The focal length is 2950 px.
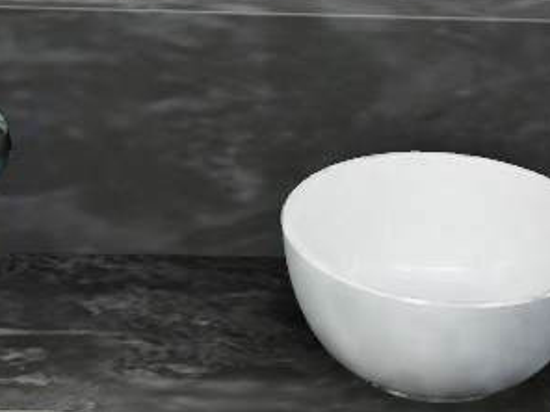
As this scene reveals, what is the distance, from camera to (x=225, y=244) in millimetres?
1127

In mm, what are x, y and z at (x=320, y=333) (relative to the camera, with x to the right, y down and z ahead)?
(16, 45, 1031)

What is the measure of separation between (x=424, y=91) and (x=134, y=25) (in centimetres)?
11.2

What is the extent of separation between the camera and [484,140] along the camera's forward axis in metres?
1.116

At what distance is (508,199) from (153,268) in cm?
13.7

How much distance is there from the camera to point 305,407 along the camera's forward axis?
3.392ft

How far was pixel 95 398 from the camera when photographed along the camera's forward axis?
103.0 centimetres

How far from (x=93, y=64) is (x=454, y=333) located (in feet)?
0.597

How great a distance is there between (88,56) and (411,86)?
0.121 meters

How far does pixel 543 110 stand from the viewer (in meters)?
1.112

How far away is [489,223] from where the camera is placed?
1093mm

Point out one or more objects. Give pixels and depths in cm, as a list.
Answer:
- white bowl [407, 299]: 99.2 cm

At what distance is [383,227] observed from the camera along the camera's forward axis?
1.093 metres

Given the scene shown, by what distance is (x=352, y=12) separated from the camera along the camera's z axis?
1.088 metres

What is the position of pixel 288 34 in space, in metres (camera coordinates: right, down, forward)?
(0.005, -0.063, 1.088)
